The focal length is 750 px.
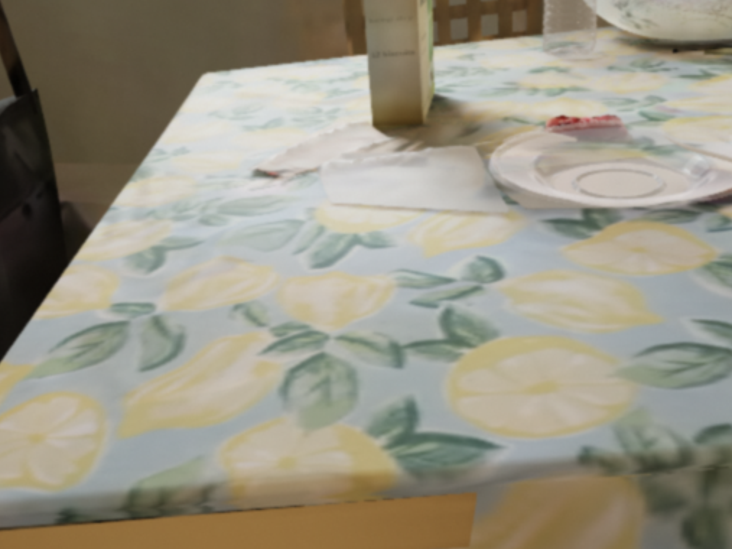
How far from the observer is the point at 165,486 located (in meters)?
0.294

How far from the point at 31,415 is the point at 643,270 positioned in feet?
1.056

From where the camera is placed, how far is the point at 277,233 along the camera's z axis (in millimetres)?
513

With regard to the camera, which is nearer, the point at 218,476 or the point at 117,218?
the point at 218,476

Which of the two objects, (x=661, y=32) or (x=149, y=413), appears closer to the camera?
(x=149, y=413)

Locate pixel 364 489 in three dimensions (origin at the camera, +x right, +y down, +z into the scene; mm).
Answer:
(-1, 81, 292)

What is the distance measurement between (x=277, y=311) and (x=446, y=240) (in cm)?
12.6

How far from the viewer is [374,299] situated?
0.417 meters

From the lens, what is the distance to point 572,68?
875 mm

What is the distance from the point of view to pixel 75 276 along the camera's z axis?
47.6 cm

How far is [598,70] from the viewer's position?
85.7 centimetres

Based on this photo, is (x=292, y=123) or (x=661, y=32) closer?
(x=292, y=123)

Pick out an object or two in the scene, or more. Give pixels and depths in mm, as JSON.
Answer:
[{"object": "plate", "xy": [661, 175], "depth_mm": 538}]

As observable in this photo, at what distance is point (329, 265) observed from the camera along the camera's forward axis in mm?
461

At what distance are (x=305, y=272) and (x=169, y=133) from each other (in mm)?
401

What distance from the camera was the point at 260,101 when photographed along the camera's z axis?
0.878 metres

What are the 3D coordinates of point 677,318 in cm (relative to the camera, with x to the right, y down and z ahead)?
(14.8, 2.1, 37.6)

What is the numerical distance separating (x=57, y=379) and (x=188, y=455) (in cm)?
10.3
